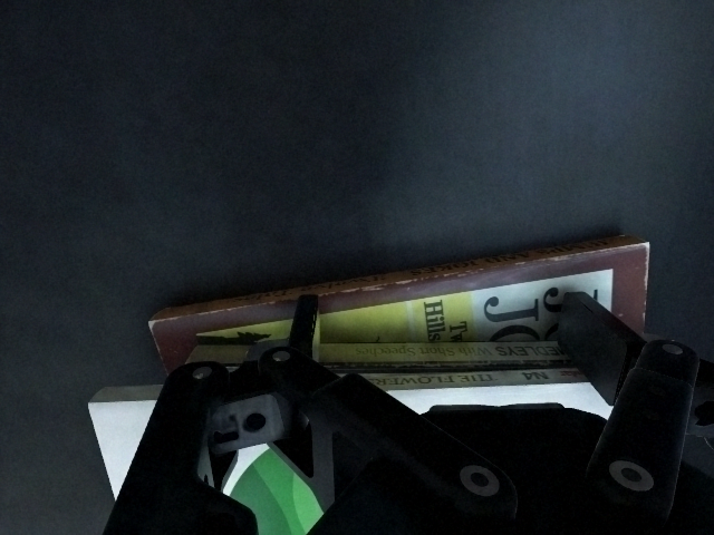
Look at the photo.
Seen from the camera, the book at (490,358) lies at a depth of six inches.
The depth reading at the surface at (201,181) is six inches.
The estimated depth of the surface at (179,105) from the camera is six inches.
